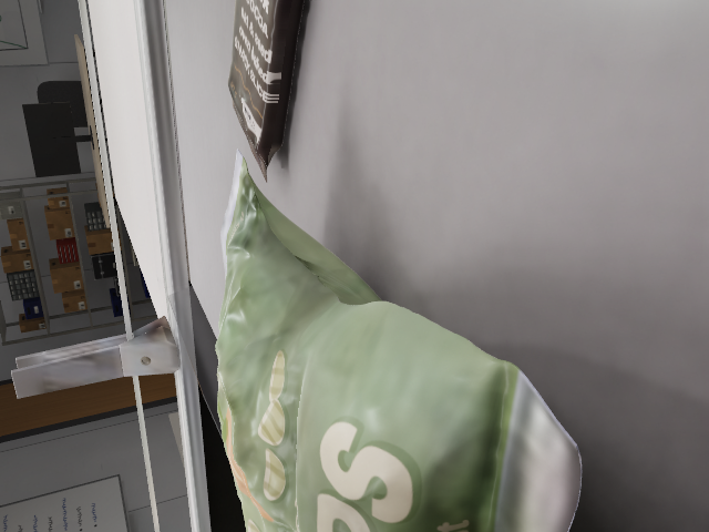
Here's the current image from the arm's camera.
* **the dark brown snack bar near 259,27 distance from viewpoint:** 27 centimetres
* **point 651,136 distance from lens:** 12 centimetres
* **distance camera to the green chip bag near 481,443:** 11 centimetres
